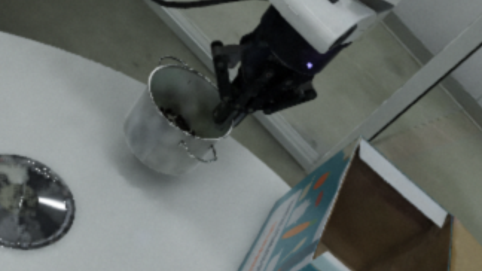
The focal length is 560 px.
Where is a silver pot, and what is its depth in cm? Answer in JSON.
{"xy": [186, 94], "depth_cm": 60.6}
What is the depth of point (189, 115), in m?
0.62
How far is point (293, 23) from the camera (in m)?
0.42
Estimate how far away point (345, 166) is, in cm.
57.8
